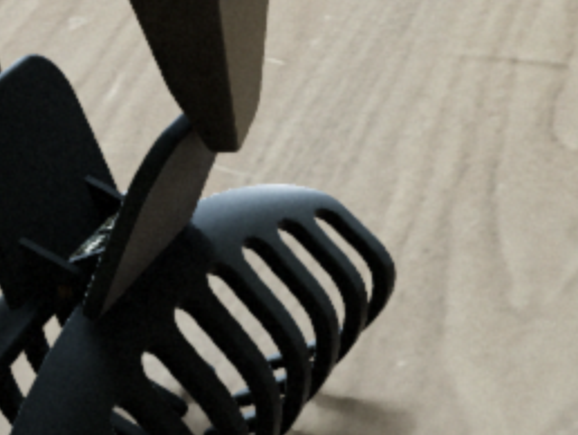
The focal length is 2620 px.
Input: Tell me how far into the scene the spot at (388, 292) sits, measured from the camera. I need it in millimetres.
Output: 385 mm.
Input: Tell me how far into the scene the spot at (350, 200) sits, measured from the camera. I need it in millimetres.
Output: 464 mm.
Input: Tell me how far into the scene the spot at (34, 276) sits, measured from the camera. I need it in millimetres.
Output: 328 mm.
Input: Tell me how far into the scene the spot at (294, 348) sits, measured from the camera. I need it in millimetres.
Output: 350 mm.
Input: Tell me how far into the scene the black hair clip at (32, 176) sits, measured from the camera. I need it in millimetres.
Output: 334 mm.
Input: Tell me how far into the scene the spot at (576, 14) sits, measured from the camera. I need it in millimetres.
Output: 555 mm.
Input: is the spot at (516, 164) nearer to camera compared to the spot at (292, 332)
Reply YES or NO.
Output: NO.
